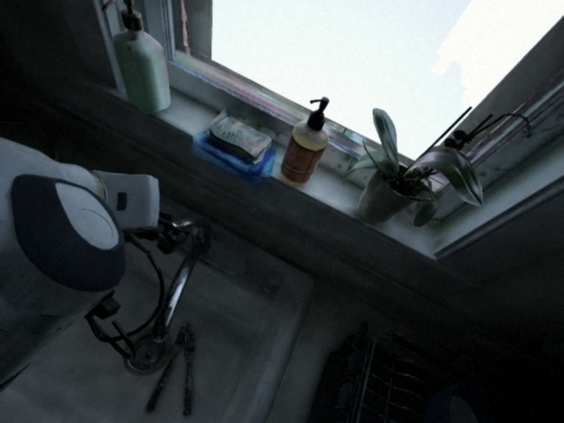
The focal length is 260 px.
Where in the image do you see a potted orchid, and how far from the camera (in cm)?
(374, 206), 46.7 cm

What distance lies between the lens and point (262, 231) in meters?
0.706

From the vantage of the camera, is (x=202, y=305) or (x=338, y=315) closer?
(x=338, y=315)

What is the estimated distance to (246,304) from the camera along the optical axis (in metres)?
0.685

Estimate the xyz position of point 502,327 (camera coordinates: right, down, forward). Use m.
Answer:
(0.517, 0.271, 0.601)

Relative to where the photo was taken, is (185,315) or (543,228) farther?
(185,315)

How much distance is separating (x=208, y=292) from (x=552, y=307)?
2.533ft

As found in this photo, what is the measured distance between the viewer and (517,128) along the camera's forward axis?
390mm

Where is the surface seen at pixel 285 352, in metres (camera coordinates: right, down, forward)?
(0.009, 0.315, 0.571)

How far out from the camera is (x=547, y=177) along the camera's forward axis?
1.143 feet

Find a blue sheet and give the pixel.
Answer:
[229,159]

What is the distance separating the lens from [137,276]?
0.769 meters

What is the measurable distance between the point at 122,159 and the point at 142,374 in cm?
58.4

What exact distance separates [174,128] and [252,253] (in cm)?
35.6

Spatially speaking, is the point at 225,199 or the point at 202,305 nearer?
the point at 225,199

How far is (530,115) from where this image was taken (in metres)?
0.374

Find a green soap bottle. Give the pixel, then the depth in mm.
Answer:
[147,85], 485 mm

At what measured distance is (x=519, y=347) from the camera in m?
0.626

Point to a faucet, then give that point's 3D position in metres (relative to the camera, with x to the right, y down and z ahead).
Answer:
(198, 232), at (-0.184, 0.046, 0.566)

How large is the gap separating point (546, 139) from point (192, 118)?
62.3 cm

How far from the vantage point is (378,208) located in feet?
1.515
